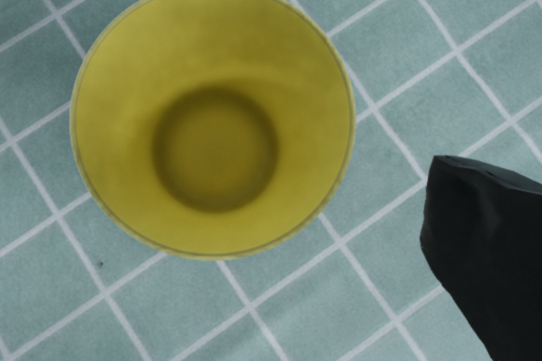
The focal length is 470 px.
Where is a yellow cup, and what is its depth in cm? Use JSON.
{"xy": [237, 169], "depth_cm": 20.2}
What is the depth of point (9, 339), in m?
0.195
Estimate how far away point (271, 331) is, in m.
0.194
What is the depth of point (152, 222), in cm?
13.9
